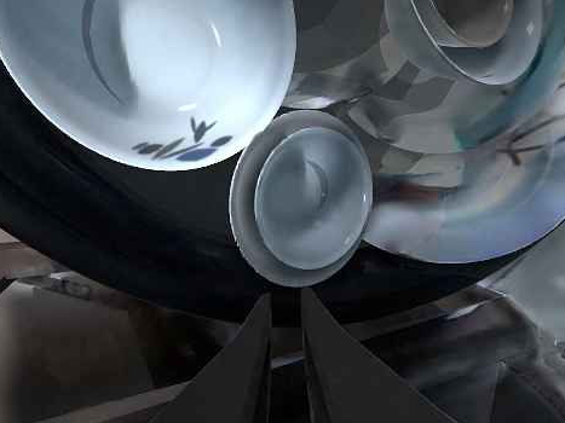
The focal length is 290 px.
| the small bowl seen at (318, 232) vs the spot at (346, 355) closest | The spot at (346, 355). |
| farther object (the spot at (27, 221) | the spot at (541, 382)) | The spot at (541, 382). |
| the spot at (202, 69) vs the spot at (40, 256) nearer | The spot at (202, 69). |
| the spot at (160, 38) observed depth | 20.5 cm. |
